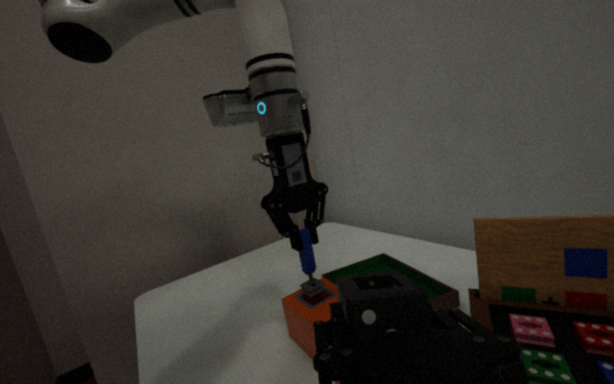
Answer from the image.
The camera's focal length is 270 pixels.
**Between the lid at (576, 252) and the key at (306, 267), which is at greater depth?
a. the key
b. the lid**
a

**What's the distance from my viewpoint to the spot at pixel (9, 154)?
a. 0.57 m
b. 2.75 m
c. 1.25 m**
c

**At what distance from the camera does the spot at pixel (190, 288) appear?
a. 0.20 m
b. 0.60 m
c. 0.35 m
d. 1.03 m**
b

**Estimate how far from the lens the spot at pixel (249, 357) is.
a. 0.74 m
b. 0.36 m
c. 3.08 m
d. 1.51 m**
b

